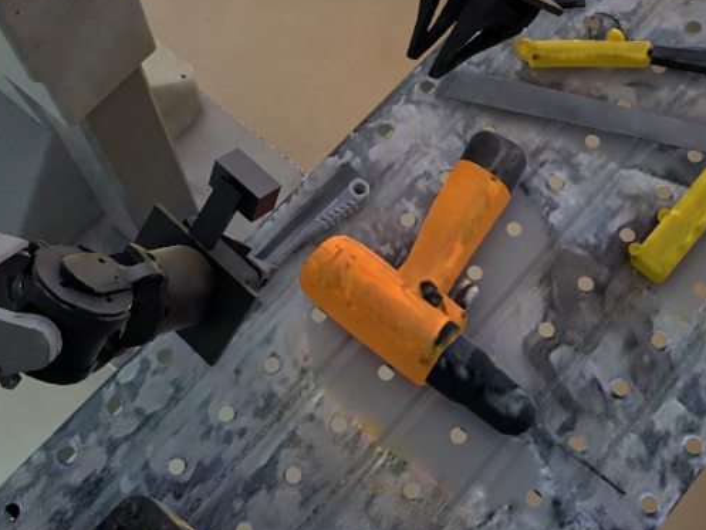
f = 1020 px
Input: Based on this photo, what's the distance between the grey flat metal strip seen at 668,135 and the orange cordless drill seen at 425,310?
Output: roughly 26 cm
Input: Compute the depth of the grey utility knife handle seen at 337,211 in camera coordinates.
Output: Roughly 82 cm.
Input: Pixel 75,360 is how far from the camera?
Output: 60 cm.
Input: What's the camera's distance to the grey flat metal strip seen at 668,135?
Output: 82 cm or so.
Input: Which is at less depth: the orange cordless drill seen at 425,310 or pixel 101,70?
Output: The orange cordless drill seen at 425,310, by the look of it.
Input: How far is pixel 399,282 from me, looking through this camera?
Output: I'd say 75 cm.
